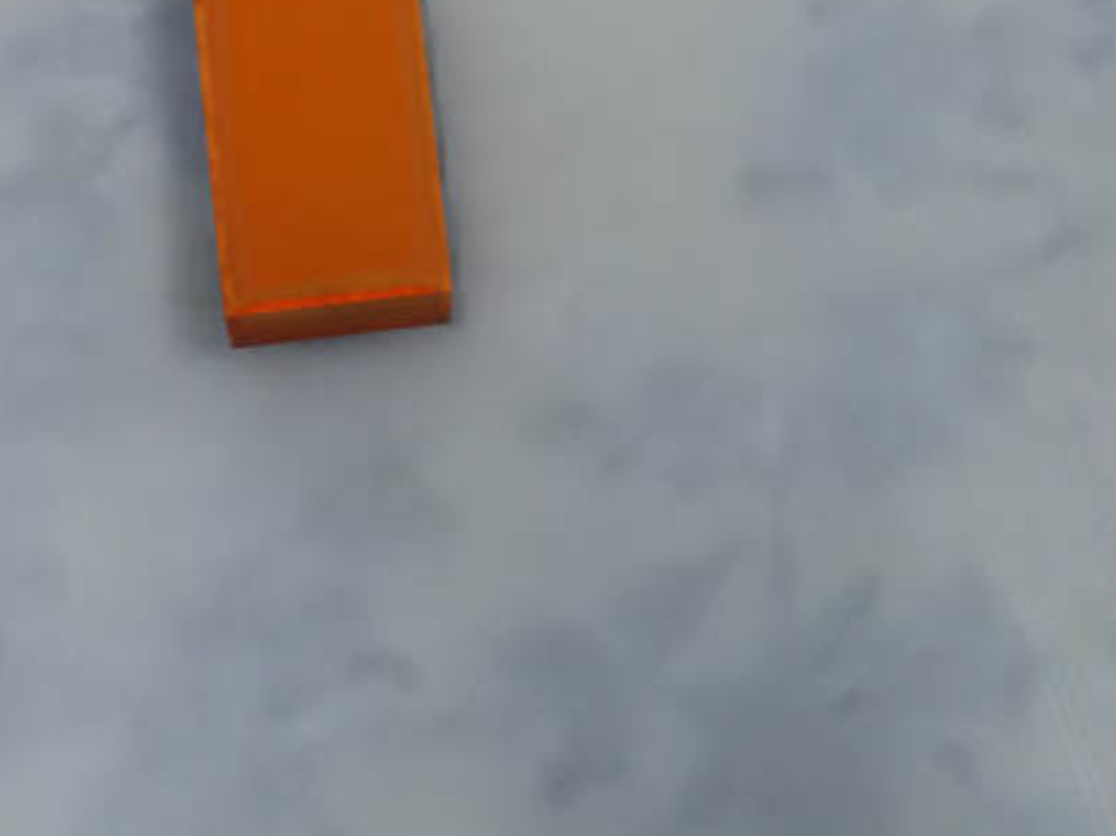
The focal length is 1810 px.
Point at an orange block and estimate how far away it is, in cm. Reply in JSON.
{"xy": [319, 47], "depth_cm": 25.7}
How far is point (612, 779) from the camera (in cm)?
23.3
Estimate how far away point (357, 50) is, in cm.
25.8
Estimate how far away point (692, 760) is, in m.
0.236
